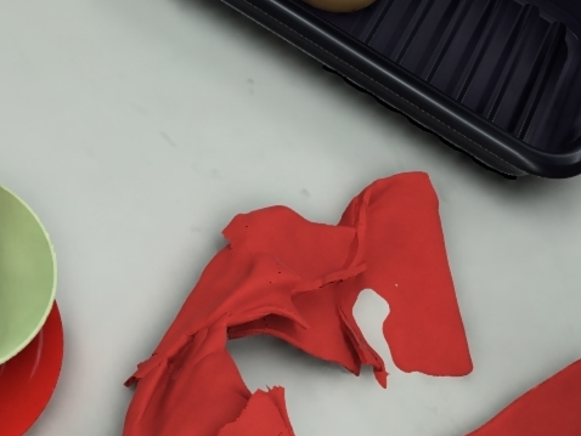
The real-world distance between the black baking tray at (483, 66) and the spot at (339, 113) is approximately 91 mm.
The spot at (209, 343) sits 375 mm from the camera.
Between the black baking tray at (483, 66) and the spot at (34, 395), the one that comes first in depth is the spot at (34, 395).
